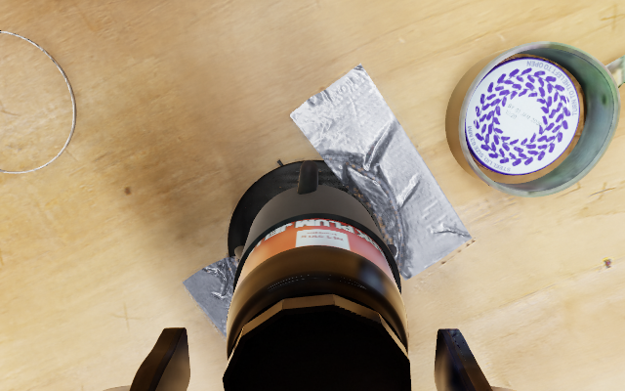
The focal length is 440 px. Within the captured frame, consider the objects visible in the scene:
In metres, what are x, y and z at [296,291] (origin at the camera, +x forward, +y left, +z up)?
(0.143, 0.005, -0.032)

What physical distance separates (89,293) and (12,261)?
0.165 feet

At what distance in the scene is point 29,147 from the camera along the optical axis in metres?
0.25

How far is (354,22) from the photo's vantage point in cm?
23.8

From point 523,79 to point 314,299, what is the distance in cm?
18.2

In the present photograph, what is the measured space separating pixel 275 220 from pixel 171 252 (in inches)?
3.98

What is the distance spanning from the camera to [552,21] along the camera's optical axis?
239 mm

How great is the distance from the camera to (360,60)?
0.24 meters

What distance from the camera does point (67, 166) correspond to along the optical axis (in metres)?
0.26

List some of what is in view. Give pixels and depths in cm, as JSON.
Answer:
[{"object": "black holder", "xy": [374, 168], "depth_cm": 25.6}, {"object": "hollow ring", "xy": [586, 152], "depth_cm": 23.9}]

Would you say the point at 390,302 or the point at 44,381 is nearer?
the point at 390,302

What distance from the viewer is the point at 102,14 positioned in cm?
23.7

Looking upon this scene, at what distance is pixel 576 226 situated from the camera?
26.6 centimetres

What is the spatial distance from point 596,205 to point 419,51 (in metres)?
0.14

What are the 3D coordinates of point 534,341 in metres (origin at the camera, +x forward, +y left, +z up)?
(0.284, -0.145, -0.095)

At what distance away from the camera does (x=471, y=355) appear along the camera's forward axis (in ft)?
0.43

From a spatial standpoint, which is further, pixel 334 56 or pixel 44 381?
pixel 44 381

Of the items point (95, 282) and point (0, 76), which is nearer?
point (0, 76)
